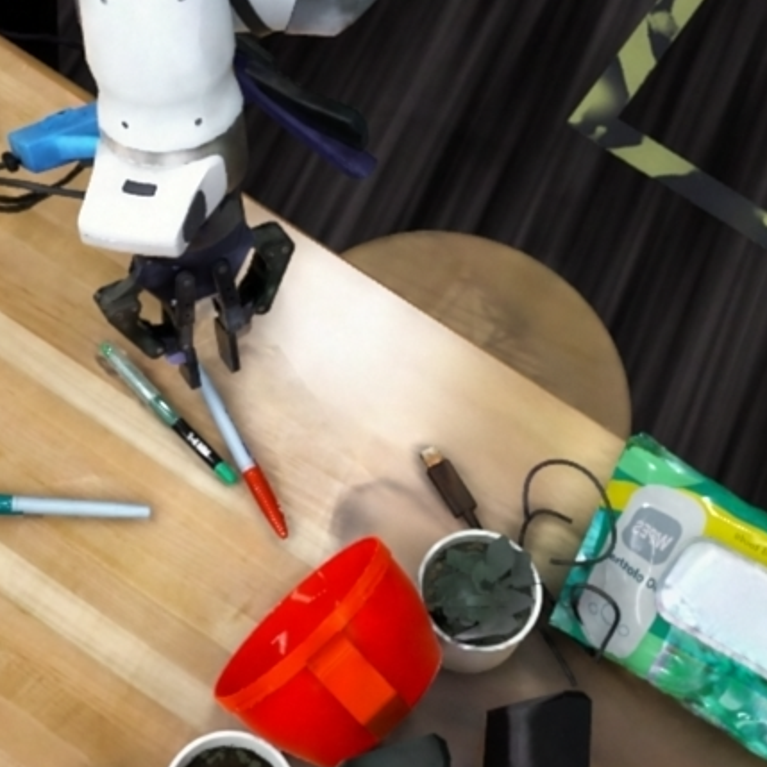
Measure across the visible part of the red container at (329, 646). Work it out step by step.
Physical size ~ 12.7 cm
Edges: (262, 739), (415, 586)
Size in the image = sqrt((415 - 262)**2 + (739 - 586)**2) = 216 px
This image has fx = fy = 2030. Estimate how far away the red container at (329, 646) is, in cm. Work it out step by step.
Distance from the camera = focal length * physical size / size in the image = 2030 * 12.7 / 216 = 119.4 cm
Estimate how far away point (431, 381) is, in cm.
141.8
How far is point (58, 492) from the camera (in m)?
1.336
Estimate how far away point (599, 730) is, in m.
1.306
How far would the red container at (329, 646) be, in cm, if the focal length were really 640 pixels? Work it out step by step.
Distance from the camera = focal length * physical size / size in the image = 640 * 12.7 / 216 = 37.6 cm
